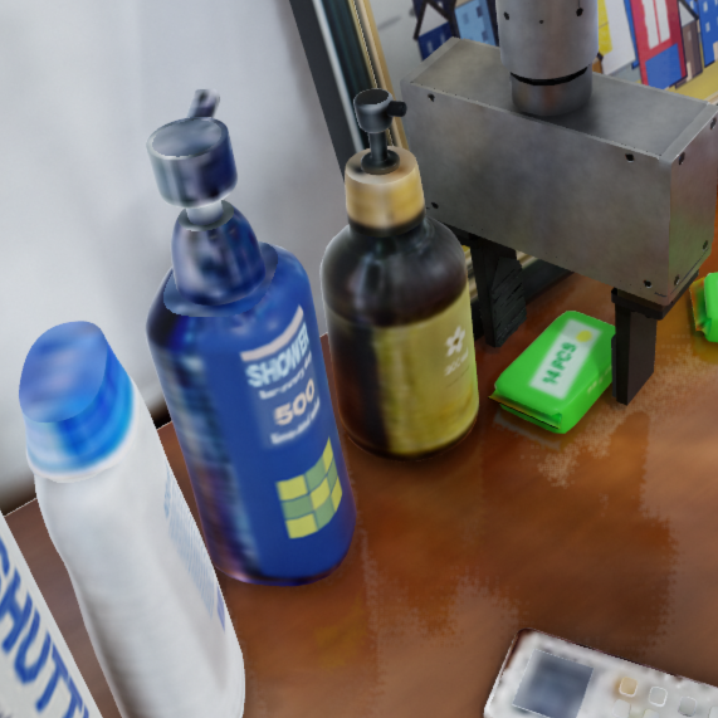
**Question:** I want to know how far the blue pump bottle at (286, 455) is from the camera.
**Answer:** 47.8cm or so.

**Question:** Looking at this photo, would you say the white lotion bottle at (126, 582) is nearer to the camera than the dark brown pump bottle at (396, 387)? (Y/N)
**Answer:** Y.

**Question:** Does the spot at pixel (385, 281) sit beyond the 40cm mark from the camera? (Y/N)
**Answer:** Y.

